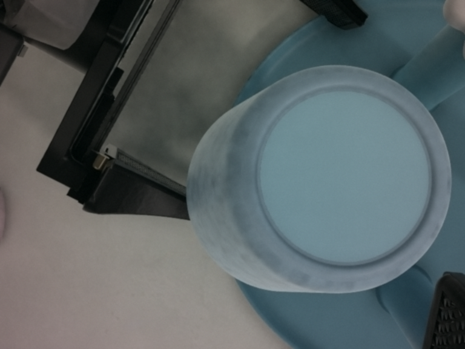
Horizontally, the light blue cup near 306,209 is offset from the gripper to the right.
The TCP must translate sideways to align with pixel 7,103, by 0.11 m left.
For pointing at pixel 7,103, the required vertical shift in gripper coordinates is down.
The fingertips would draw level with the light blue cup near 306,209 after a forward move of 0.04 m.
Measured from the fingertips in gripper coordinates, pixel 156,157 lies 0.03 m left, 0.05 m down and 0.18 m forward.
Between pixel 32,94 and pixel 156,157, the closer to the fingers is pixel 156,157.
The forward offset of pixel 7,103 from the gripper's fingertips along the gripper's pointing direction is 0.21 m.
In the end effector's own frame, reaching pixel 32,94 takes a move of 0.10 m left, 0.02 m down and 0.21 m forward.
